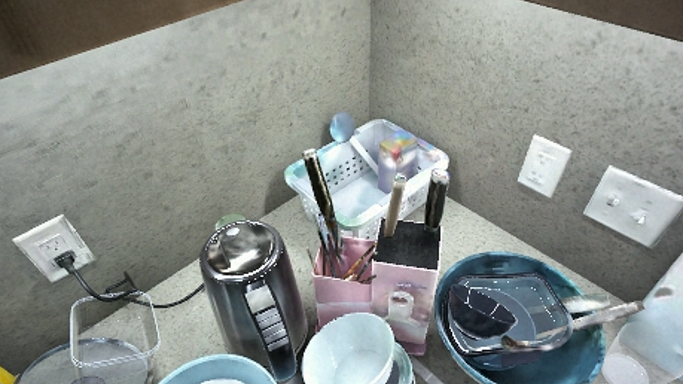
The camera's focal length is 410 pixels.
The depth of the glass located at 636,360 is 69.9 centimetres.
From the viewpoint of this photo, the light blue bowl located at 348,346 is 68.6 centimetres away.
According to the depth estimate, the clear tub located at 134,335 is 75.9 centimetres from the camera.
